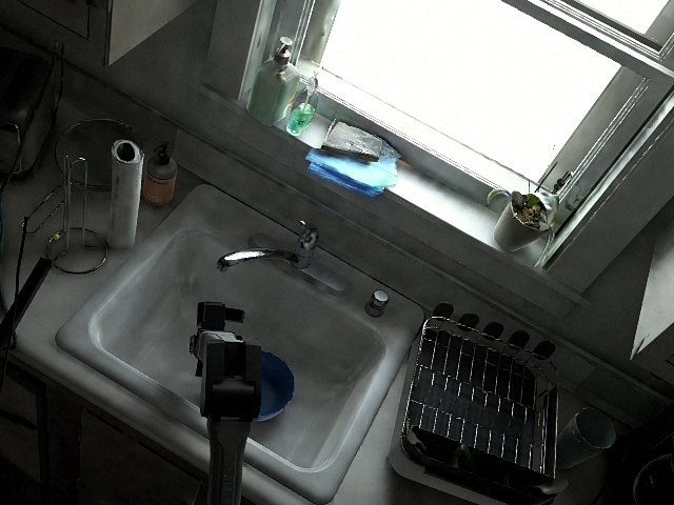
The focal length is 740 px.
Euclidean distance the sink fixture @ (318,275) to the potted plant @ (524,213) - 0.5m
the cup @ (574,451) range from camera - 1.5m
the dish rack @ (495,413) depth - 1.6m
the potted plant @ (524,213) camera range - 1.5m
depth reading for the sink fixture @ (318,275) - 1.7m
